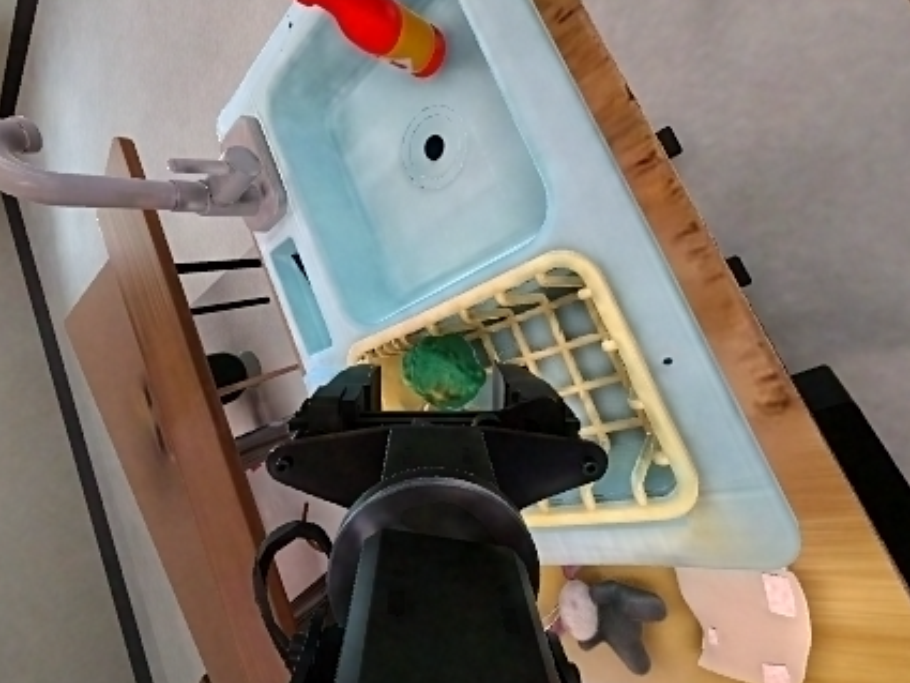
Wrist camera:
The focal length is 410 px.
gripper axis vs the green broccoli toy: inside 50mm? Yes or no? Yes.
Along the approach vector, what's the offset from the TCP to the blue sink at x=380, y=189 in mm? Just the number. 165
Along the line the hand is pointing, how far ahead of the fingertips does the gray faucet spout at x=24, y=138 lie in mm? Just the number. 89
If I wanted my jaws lined up with the blue sink, how far would I slide sideways in mm? Just the number. Use signs: + is left. 40
How far is the gray faucet handle from the end effector fingertips in mm? Just the number. 199
How far is the gray plush mouse from the tool's pointing line, up or down, in the wrist camera image in mm? Just the number. Positive means up. -178
How far must the fingertips go to be at the spot at x=778, y=643 in mm? Just the number. 243
Is the gray plush mouse further left than the gripper is? Yes or no? No.
